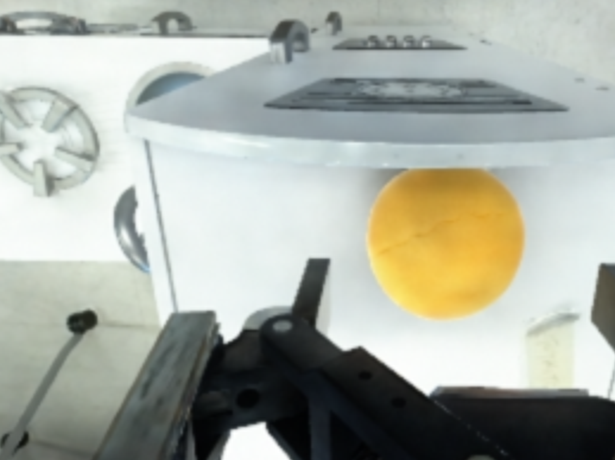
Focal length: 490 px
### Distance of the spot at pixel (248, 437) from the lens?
About 309 millimeters from the camera.

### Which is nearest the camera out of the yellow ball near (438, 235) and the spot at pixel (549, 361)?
The yellow ball near (438, 235) is in front.

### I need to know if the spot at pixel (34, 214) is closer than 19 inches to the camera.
No.

